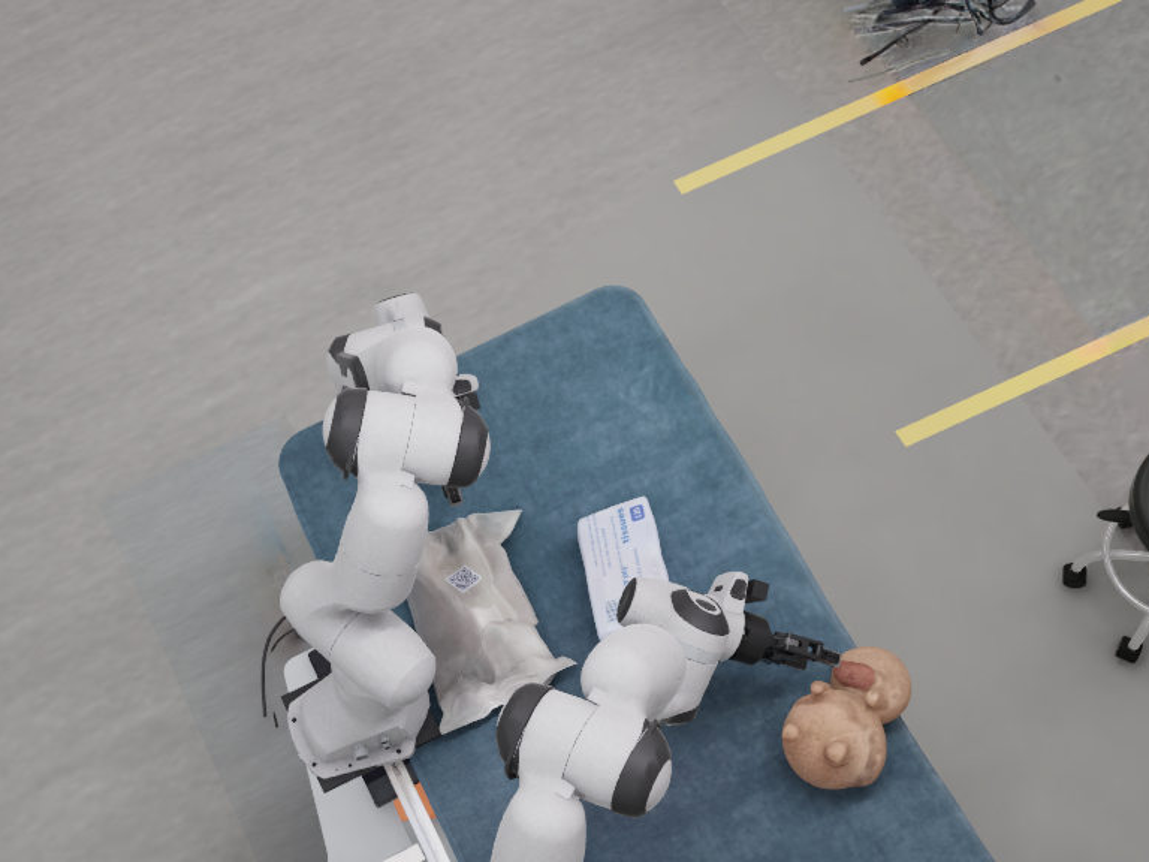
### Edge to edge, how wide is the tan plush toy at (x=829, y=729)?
roughly 13 centimeters

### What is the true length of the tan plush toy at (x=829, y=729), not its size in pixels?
roughly 23 centimeters

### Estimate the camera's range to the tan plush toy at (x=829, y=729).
roughly 254 centimeters

